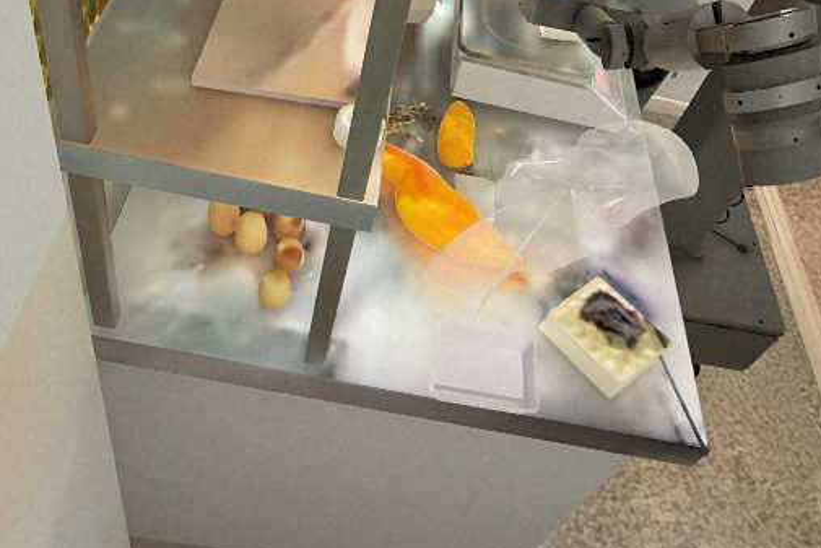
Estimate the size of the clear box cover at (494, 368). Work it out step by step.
Real span: about 13.8 cm
Edge pixels: (430, 358), (538, 376)
Span in pixels = sqrt((538 - 430)^2 + (376 - 358)^2) = 109 px
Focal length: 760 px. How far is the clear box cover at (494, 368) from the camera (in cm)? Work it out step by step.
Depth = focal length * real span / span in pixels = 760 * 13.8 / 109 = 96.2 cm
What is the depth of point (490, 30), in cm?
128.4
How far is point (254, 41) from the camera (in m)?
0.808
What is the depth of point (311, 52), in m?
0.817
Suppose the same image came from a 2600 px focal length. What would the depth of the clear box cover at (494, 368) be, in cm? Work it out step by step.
Depth = focal length * real span / span in pixels = 2600 * 13.8 / 109 = 329.2 cm
